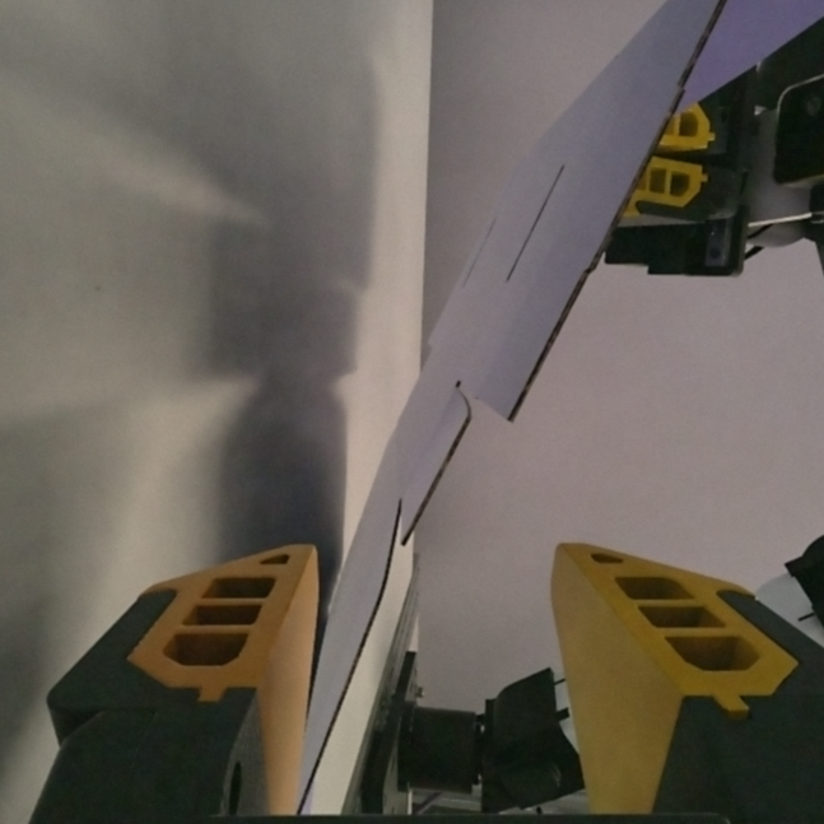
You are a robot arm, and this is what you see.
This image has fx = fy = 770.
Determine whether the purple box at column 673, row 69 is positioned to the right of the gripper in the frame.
yes

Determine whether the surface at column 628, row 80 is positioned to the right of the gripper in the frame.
yes

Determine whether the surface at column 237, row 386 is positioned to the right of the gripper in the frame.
no

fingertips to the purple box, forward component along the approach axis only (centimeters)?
around 3.0 centimeters

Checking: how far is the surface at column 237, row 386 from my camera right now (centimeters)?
around 23.3 centimeters

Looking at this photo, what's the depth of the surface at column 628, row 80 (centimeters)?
around 17.7 centimeters

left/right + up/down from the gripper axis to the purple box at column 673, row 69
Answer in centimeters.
right 4.3 centimeters, up 9.2 centimeters

